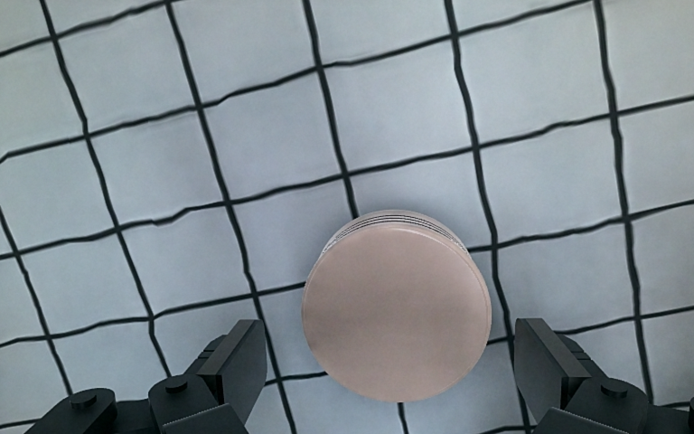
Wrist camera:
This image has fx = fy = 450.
Operator: What distance separates the spot at x=116, y=34 from the camera?
Robot: Approximately 16.7 centimeters
Operator: What distance separates the spot at x=88, y=216 from the camera?
Robot: Approximately 18.2 centimeters
Operator: What distance separates the spot at x=469, y=110 from the camera?
Robot: Approximately 15.9 centimeters
Operator: What distance separates the spot at x=496, y=56 from the camera?
Robot: Approximately 15.5 centimeters
